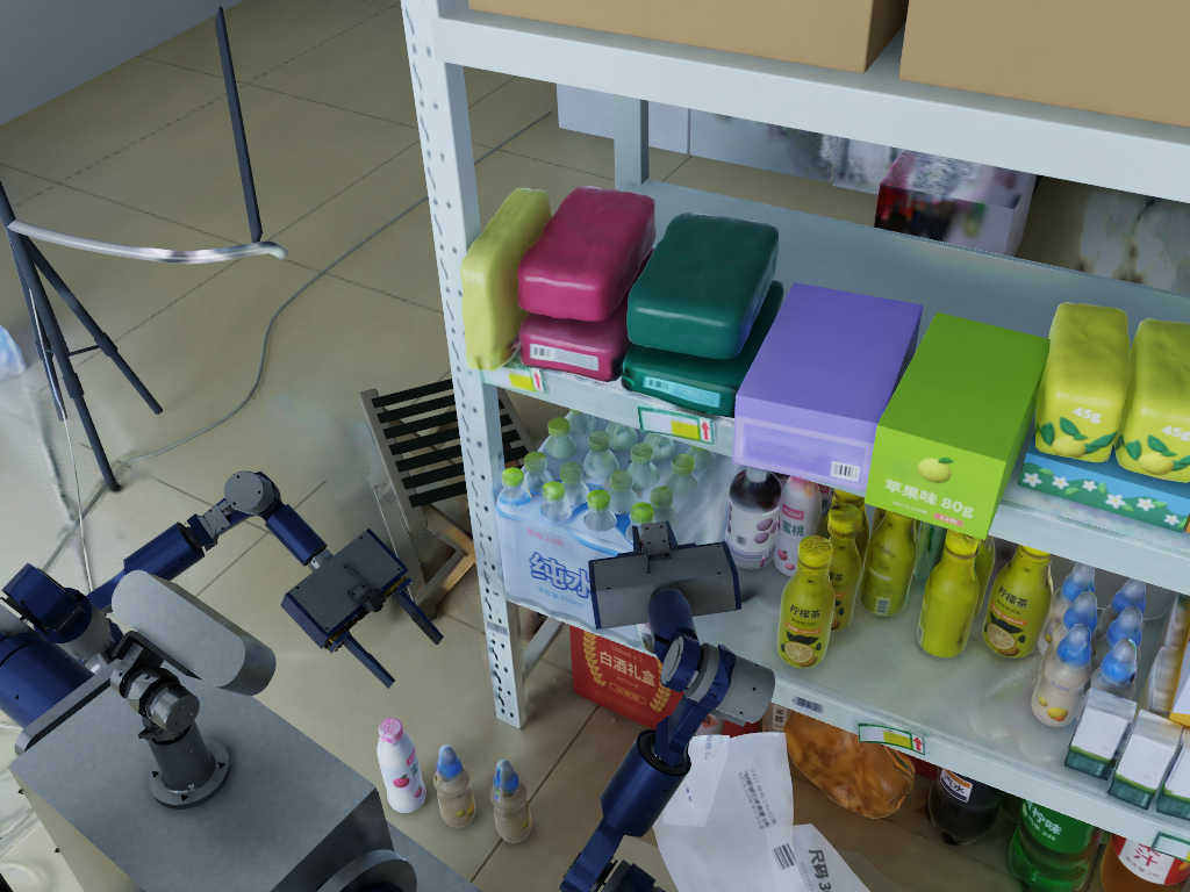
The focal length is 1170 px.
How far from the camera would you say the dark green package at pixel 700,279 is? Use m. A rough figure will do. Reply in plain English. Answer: About 1.4m.
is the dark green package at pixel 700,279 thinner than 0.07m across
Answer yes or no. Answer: No.
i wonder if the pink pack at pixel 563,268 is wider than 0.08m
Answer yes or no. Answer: Yes.
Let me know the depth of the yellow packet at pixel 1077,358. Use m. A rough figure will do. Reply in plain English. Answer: It's roughly 1.2m from the lens.
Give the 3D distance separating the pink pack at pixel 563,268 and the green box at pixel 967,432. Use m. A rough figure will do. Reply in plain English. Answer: Straight line: 0.5m.
